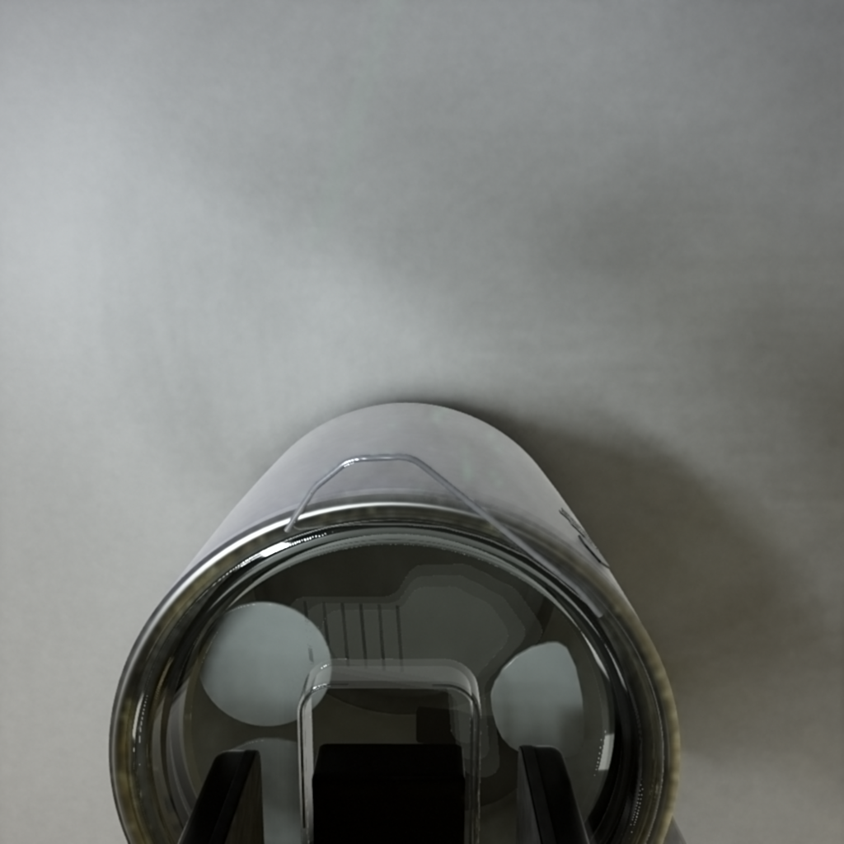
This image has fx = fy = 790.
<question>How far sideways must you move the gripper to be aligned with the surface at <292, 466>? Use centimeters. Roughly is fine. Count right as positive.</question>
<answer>-2</answer>
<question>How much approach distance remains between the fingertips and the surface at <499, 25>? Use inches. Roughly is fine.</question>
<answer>4</answer>
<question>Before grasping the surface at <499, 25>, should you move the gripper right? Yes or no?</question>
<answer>yes</answer>
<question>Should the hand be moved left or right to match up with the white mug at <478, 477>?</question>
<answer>right</answer>
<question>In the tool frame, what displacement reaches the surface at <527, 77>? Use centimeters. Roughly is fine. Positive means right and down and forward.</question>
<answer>(3, -13, 9)</answer>
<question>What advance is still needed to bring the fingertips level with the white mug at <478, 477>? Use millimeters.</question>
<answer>16</answer>
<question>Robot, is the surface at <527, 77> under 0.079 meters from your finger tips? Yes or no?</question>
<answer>no</answer>
